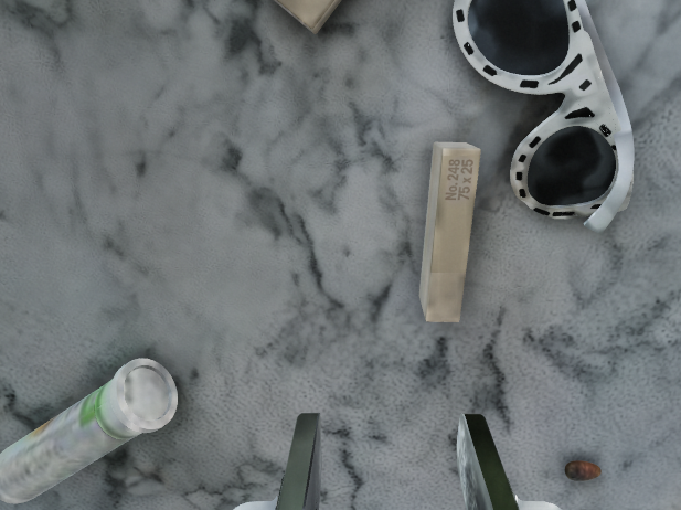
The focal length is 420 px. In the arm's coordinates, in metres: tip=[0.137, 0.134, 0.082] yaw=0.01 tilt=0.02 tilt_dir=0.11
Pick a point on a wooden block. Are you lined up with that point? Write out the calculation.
Wooden block: at (439, 294)
Going straight down, the gripper lands at: (378, 306)
Error right in the image ~ 0.024 m
Error up in the image ~ 0.020 m
Image right, in the arm's axes = (cos(yaw), sin(yaw)) = (cos(0.01), sin(0.01)) = (1.000, 0.010)
Image up, in the arm's axes = (-sin(yaw), cos(yaw)) = (-0.010, 1.000)
Move = error right * image right + error up * image up = 0.024 * (1.000, 0.010) + 0.020 * (-0.010, 1.000) = (0.024, 0.020) m
Goal = tip + move = (0.137, 0.134) + (0.024, 0.020) = (0.161, 0.154) m
Distance to move = sqrt(0.024**2 + 0.020**2) = 0.031 m
Lined up (within 0.02 m)? 0.031 >= 0.02, so no
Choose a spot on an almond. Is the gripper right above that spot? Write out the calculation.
Almond: at (585, 470)
Going straight down, the gripper lands at: (378, 306)
Error right in the image ~ 0.113 m
Error up in the image ~ -0.096 m
Image right, in the arm's axes = (cos(yaw), sin(yaw)) = (cos(0.01), sin(0.01)) = (1.000, 0.010)
Image up, in the arm's axes = (-sin(yaw), cos(yaw)) = (-0.010, 1.000)
Move = error right * image right + error up * image up = 0.113 * (1.000, 0.010) + (-0.096) * (-0.010, 1.000) = (0.114, -0.095) m
Goal = tip + move = (0.137, 0.134) + (0.114, -0.095) = (0.251, 0.039) m
Distance to move = sqrt(0.114**2 + (-0.095)**2) = 0.148 m
Lined up (within 0.02 m)? 0.148 >= 0.02, so no
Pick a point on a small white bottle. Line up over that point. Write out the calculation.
Small white bottle: at (64, 437)
Going straight down, the gripper lands at: (378, 306)
Error right in the image ~ -0.143 m
Error up in the image ~ -0.049 m
Image right, in the arm's axes = (cos(yaw), sin(yaw)) = (cos(0.01), sin(0.01)) = (1.000, 0.010)
Image up, in the arm's axes = (-sin(yaw), cos(yaw)) = (-0.010, 1.000)
Move = error right * image right + error up * image up = -0.143 * (1.000, 0.010) + (-0.049) * (-0.010, 1.000) = (-0.143, -0.050) m
Goal = tip + move = (0.137, 0.134) + (-0.143, -0.050) = (-0.006, 0.084) m
Distance to move = sqrt((-0.143)**2 + (-0.050)**2) = 0.151 m
Lined up before moving (within 0.02 m)? 0.151 >= 0.02, so no
